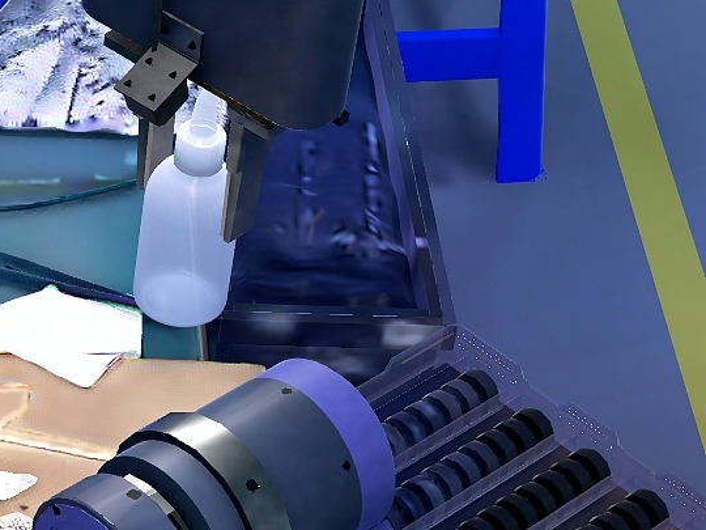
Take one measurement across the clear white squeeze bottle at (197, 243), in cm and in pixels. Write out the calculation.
Real size ≈ 5.0 cm
Endpoints: (140, 236), (235, 248)
Size in the image = √((235 - 140)² + (248 - 236)²) = 96 px
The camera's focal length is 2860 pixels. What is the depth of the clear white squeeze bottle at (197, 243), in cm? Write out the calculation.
Depth = focal length · real size / size in the image = 2860 · 5.0 / 96 = 149.0 cm
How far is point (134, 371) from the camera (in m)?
1.59
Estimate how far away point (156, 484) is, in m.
0.85
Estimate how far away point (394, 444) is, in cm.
236.7
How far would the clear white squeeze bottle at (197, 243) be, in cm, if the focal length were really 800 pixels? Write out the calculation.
Depth = focal length · real size / size in the image = 800 · 5.0 / 96 = 41.7 cm
